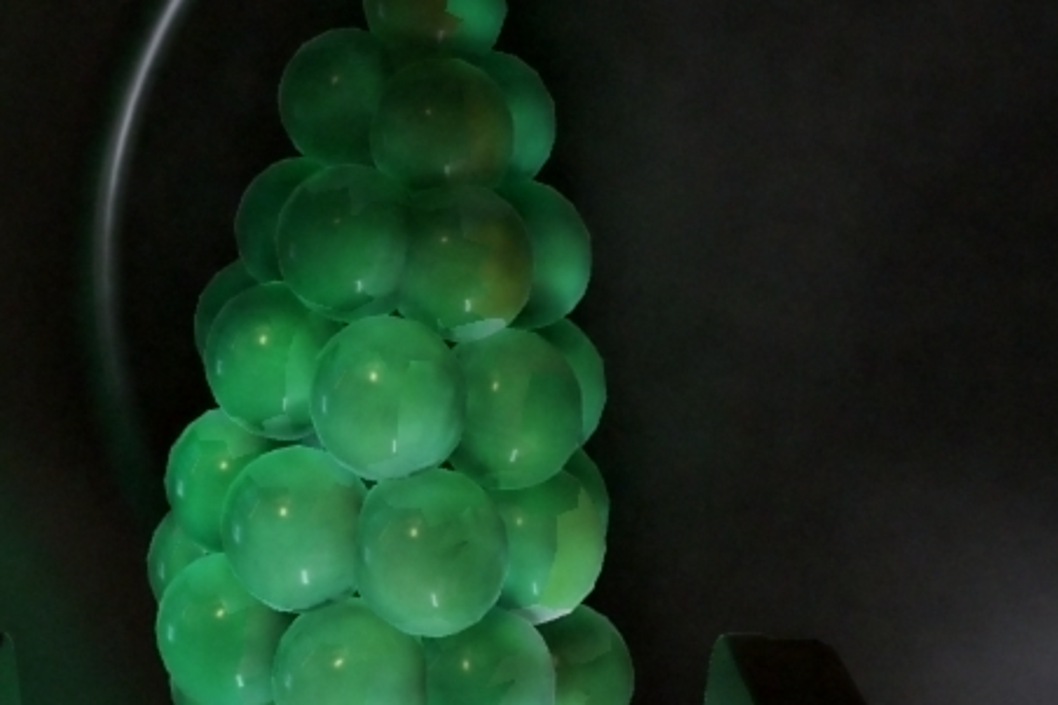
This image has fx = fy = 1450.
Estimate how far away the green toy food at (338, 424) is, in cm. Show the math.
Physical span ≈ 3.6 cm
Edges: (176, 440), (605, 398)
Span in the image = √((605 - 176)² + (440 - 398)²) = 431 px
Depth = focal length × physical span / span in the image = 1450 × 3.6 / 431 = 12.1 cm
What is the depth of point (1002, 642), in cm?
13.8
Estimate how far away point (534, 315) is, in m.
0.118
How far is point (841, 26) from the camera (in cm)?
11.9
